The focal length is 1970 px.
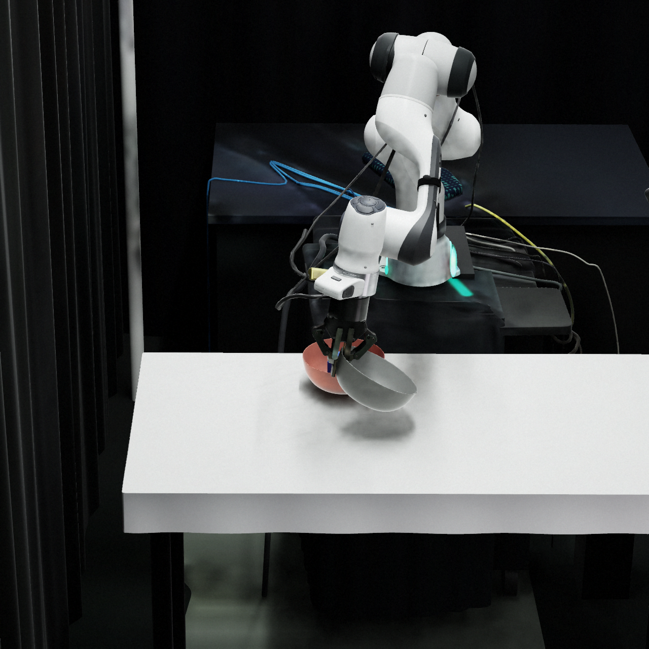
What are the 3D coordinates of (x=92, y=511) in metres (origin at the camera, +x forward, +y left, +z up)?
(5.068, 0.598, -0.481)

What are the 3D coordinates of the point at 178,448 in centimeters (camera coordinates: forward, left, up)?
(385.2, 28.6, -24.4)

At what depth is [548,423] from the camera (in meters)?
3.966

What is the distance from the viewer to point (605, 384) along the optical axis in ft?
13.548

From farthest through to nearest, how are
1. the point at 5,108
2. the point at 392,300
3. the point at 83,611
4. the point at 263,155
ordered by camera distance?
the point at 263,155 > the point at 83,611 > the point at 392,300 > the point at 5,108

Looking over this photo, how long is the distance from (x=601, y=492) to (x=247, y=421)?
2.394 feet

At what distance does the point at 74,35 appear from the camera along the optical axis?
4545mm

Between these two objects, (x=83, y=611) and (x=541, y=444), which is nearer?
(x=541, y=444)

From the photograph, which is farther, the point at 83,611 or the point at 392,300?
the point at 83,611

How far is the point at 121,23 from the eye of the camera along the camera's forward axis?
5.158m

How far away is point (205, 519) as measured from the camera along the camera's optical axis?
12.178 ft

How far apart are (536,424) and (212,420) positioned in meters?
0.654

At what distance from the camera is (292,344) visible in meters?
5.262

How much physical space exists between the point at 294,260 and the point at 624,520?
5.448 feet

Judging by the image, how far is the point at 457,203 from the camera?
515.1 cm

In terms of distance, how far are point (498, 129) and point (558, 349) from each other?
0.756 metres

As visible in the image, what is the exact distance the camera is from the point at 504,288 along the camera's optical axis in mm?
4484

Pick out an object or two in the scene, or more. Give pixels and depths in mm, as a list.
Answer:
- grey bowl [373, 382]: 3806 mm
